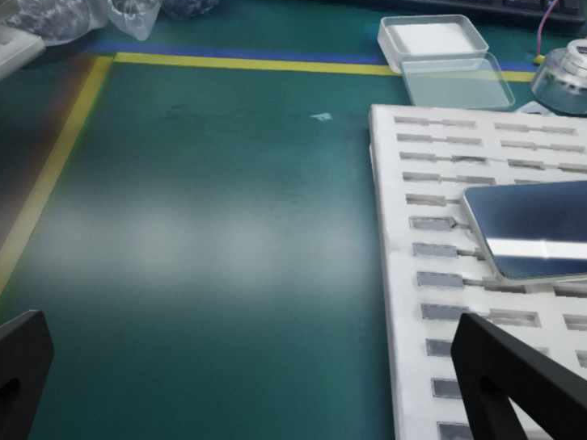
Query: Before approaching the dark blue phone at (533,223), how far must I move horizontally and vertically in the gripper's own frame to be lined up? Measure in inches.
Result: right: 6.4 inches; down: 2.4 inches
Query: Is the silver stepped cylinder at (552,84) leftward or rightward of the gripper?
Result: right
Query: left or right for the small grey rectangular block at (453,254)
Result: right
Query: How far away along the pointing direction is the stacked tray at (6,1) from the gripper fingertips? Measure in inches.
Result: 9.7 inches
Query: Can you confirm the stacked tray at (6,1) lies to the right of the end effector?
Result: no
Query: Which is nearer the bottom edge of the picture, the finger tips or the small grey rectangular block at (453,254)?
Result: the finger tips
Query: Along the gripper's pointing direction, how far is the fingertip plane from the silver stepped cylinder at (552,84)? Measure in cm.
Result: 28.9 centimetres
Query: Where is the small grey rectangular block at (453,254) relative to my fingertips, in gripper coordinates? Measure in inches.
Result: right: 4.4 inches; down: 2.9 inches; forward: 5.1 inches
